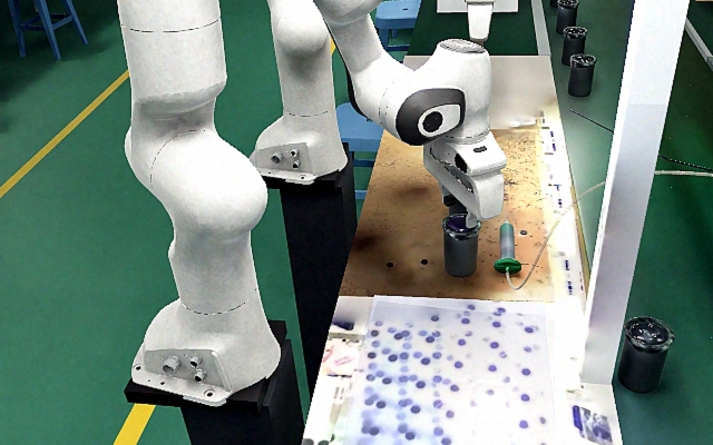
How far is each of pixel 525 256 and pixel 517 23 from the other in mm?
1255

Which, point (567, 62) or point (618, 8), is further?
point (618, 8)

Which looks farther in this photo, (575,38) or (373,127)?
(373,127)

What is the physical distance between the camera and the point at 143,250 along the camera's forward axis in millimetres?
2706

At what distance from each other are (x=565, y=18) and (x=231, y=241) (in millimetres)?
1695

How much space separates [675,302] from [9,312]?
7.085 ft

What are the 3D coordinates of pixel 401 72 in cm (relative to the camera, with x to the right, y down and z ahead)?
(6.5, -21.7, 102.6)

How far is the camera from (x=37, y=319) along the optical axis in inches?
94.83

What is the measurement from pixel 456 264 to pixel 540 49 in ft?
3.661

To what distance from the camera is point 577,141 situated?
165.8 centimetres

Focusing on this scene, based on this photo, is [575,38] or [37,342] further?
[37,342]

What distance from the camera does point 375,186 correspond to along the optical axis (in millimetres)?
1510

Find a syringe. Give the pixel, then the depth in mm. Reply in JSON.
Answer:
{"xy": [504, 234], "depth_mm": 1293}

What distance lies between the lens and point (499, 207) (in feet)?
3.532

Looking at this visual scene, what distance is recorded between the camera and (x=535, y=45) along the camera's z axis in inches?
83.81

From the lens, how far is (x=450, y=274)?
1.239 m

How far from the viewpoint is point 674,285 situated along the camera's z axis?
1217 millimetres

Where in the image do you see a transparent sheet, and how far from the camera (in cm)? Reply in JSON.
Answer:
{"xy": [529, 307], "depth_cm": 116.0}

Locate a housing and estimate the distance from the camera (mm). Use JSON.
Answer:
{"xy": [575, 87], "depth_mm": 1842}

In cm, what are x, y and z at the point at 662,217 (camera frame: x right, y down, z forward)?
(59.9, -1.0, 138.5)
